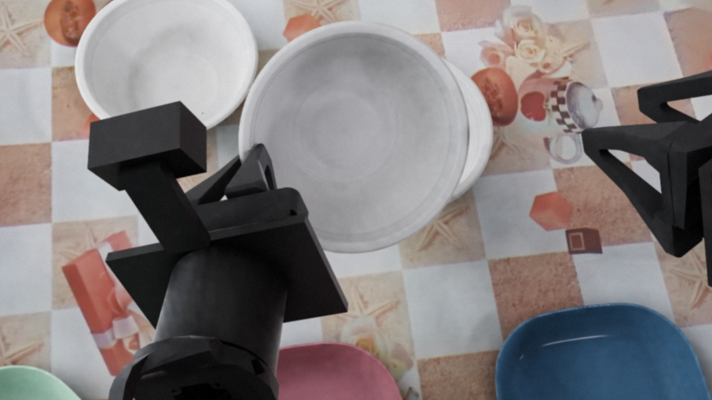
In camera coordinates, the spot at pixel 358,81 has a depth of 499 millimeters.
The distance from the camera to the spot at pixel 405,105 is 505 millimeters.
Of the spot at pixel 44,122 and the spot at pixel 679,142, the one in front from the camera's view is the spot at pixel 679,142.
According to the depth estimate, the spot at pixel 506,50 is 667 millimeters from the camera.
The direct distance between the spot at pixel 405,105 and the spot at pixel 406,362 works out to 187 millimeters.
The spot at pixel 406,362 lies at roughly 570 millimeters from the camera.
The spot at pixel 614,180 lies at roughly 421 millimeters from the camera.
